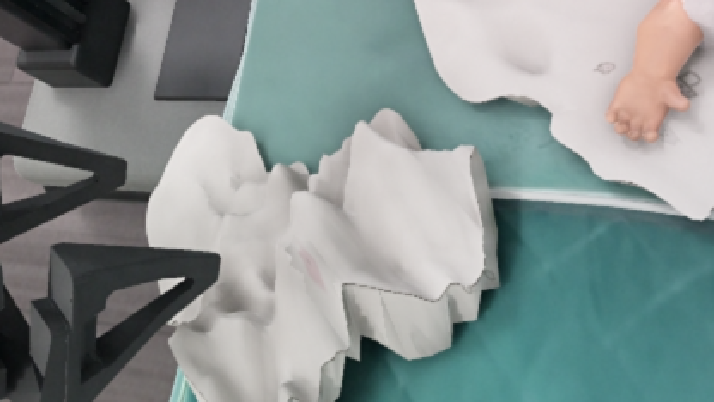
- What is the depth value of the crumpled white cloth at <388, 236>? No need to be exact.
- The distance between the lens and the crumpled white cloth at <388, 236> is 34 cm.
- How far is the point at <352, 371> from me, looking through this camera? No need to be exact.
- The estimated depth of the point at <352, 371> from the camera is 37 cm.
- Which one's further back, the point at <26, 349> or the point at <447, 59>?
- Comparing the point at <447, 59> and the point at <26, 349>, the more distant object is the point at <447, 59>.
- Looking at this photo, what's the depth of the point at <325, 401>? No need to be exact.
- The point at <325, 401> appears at a camera distance of 34 cm.
